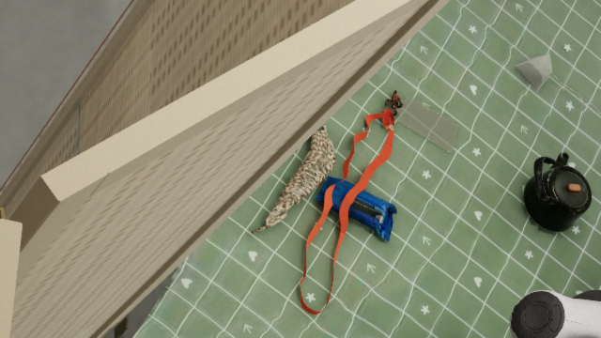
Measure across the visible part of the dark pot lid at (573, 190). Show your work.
Real size ≈ 5.9 cm
Opposite edges: (555, 178), (586, 200)
Size in the image = √((586 − 555)² + (200 − 178)²) = 38 px
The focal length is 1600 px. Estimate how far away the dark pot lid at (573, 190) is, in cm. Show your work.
Distance = focal length × real size ÷ size in the image = 1600 × 5.9 ÷ 38 = 248.4 cm
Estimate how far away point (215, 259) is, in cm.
210.1
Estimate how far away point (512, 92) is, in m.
2.454
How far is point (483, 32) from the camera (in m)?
2.480
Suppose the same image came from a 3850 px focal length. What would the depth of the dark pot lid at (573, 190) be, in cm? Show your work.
Distance = focal length × real size ÷ size in the image = 3850 × 5.9 ÷ 38 = 597.8 cm
